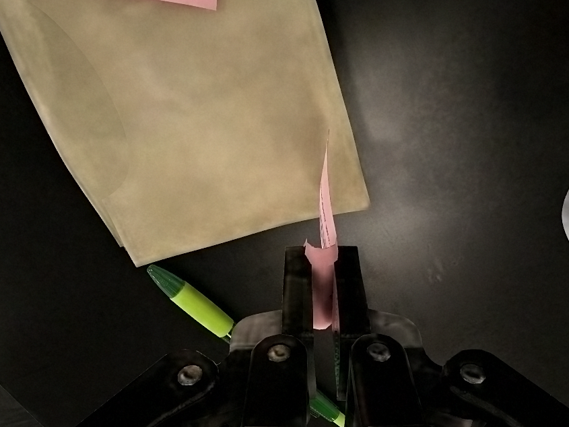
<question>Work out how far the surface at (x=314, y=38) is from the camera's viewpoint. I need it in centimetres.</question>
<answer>Depth: 19.2 cm.</answer>
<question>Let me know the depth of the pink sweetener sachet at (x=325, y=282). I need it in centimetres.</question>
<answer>I'd estimate 14.5 cm.</answer>
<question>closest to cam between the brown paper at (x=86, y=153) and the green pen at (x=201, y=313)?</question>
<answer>The brown paper is closer to the camera.</answer>
